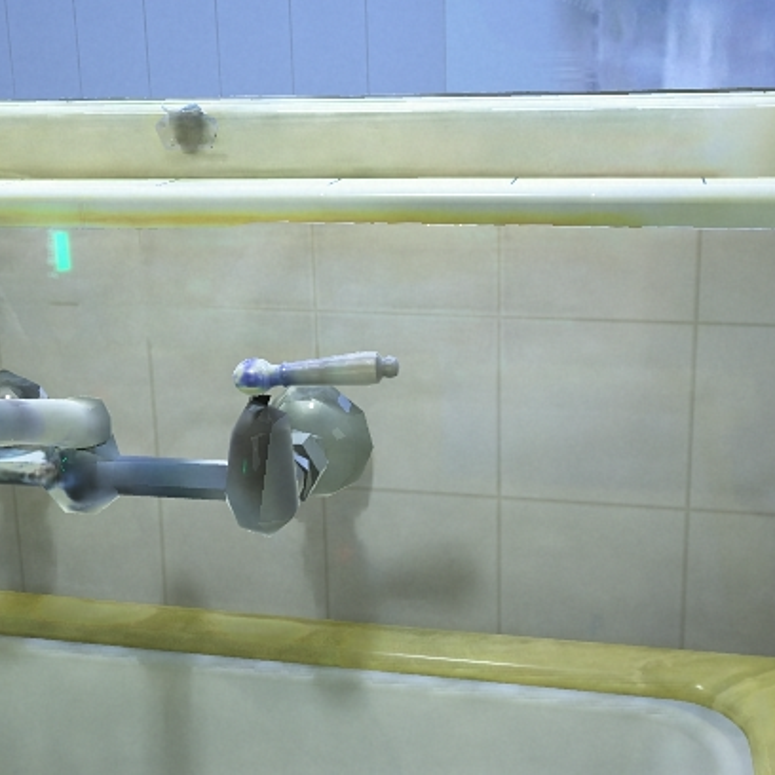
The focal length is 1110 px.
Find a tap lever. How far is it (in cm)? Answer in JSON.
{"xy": [325, 369], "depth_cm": 56.0}
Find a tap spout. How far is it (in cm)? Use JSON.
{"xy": [33, 422], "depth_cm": 53.3}
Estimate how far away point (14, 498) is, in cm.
73.7
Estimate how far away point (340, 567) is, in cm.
69.5
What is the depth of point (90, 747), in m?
0.717
